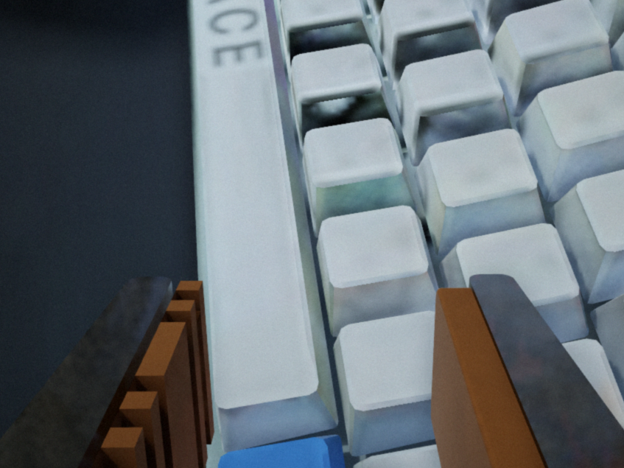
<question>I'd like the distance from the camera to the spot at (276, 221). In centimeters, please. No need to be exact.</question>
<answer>11 centimeters</answer>
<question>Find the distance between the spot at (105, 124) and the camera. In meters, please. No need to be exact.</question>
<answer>0.17 meters</answer>
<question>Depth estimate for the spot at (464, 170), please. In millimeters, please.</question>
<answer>110 millimeters</answer>
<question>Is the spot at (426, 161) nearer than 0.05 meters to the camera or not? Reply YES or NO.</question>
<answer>NO</answer>
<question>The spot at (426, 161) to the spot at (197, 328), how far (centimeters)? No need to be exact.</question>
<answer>6 centimeters</answer>
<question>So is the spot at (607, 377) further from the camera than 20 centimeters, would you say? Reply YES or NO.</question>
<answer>NO</answer>
